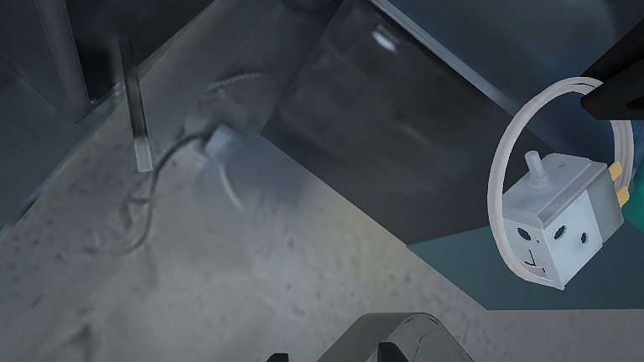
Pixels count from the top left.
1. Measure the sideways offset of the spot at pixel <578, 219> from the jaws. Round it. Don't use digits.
four inches right
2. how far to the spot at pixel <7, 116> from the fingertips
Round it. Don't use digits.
ten inches
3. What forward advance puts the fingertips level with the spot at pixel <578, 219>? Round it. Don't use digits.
four inches
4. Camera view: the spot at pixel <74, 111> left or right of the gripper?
left
